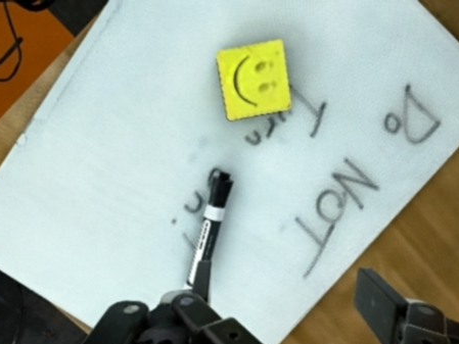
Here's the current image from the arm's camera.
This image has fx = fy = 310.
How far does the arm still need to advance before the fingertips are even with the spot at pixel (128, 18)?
10.9 centimeters

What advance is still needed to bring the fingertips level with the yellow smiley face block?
9.1 centimeters

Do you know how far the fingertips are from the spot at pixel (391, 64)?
20.3 centimeters

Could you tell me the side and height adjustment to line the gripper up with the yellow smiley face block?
left: 0.8 centimeters / up: 12.3 centimeters

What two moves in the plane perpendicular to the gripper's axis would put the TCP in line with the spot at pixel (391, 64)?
right: 10.5 centimeters / up: 13.2 centimeters

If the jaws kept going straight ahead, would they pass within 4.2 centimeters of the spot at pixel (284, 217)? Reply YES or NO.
YES

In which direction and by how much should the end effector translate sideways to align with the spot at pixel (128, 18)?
left: 10.6 centimeters

